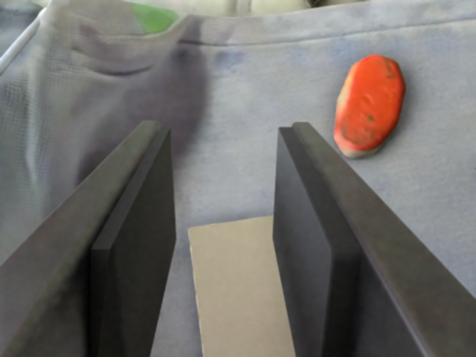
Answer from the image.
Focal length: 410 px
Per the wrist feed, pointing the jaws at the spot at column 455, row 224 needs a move down.
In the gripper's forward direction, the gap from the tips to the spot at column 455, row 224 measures 1.5 inches.
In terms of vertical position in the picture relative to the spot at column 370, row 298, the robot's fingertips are further up.
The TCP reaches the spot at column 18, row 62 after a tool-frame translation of 2.6 inches left, 0.9 inches up and 1.9 inches forward.
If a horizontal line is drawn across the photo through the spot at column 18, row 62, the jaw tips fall below it.
